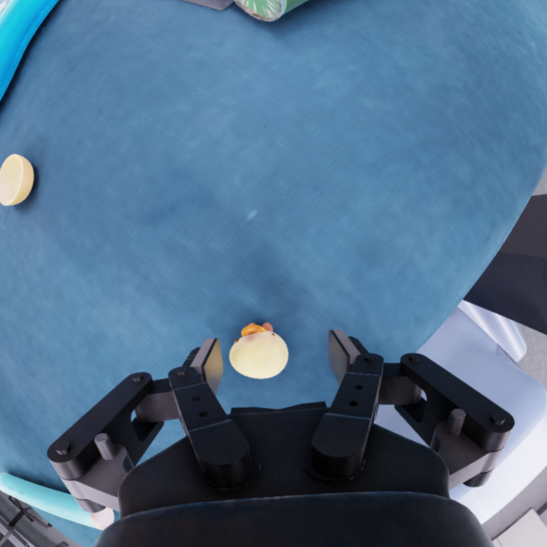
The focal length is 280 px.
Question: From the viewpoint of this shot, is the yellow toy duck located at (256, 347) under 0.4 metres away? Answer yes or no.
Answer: yes

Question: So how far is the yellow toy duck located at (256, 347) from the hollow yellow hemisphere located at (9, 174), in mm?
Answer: 280

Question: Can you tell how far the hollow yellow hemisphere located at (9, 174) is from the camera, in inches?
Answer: 6.6

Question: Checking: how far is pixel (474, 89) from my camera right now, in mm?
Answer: 156

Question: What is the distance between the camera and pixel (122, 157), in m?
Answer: 0.175

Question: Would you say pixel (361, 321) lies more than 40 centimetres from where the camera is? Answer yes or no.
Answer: no

